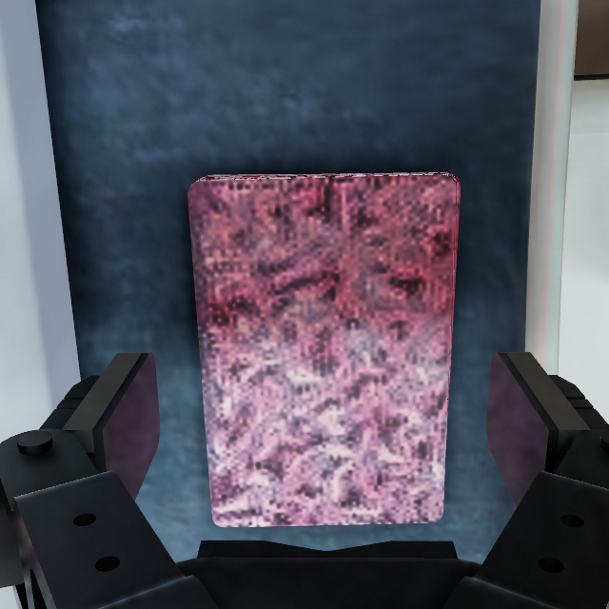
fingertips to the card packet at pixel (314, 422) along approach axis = 1.7 centimetres
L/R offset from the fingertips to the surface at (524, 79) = 4.3 centimetres to the right
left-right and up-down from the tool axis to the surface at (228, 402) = 2.2 centimetres to the left, 1.1 centimetres down
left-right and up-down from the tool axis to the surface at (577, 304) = 19.5 centimetres to the right, 10.1 centimetres down
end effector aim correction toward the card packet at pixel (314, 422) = 0.2 centimetres to the left, 1.6 centimetres down
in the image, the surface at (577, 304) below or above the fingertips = above
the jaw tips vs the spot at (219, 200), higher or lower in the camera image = lower
